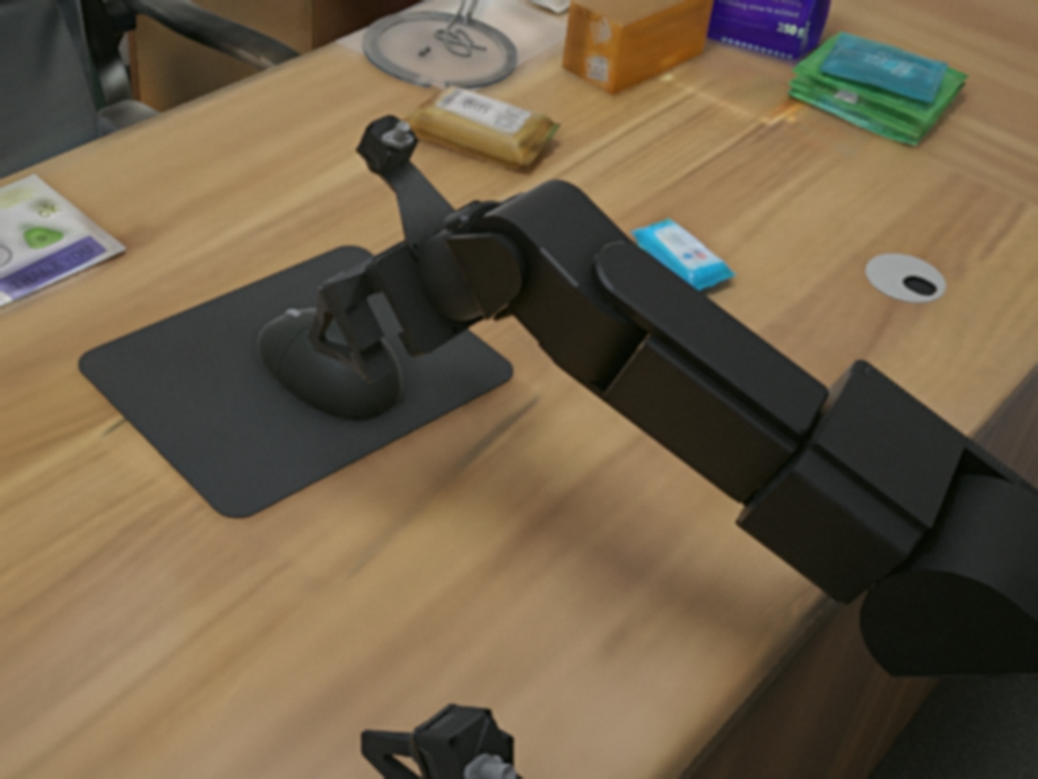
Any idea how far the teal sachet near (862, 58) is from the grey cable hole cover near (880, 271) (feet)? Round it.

1

